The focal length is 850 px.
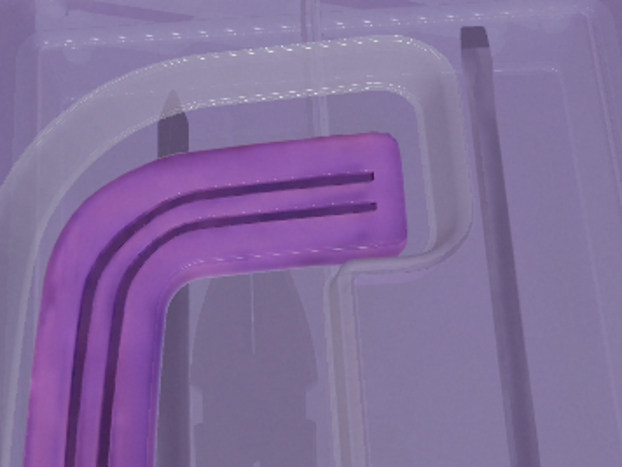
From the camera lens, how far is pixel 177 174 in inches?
4.79

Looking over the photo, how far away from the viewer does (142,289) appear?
0.381ft

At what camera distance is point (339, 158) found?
4.84 inches

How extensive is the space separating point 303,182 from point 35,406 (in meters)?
0.048

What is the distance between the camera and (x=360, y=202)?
121 millimetres

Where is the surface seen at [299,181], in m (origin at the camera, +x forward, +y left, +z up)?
(0.122, 0.002, 0.007)

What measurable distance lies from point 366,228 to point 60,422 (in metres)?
0.049

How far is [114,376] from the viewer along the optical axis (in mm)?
113

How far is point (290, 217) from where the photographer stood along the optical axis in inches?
4.75

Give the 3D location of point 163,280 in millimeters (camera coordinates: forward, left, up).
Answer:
(117, 21, -7)

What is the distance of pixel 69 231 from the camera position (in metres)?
0.119

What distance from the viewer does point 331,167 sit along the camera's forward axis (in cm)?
12.3

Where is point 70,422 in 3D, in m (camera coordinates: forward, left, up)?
(0.111, 0.032, -0.025)

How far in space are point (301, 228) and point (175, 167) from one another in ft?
0.067

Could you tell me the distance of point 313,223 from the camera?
0.120m

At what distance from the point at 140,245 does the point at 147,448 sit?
2.8cm
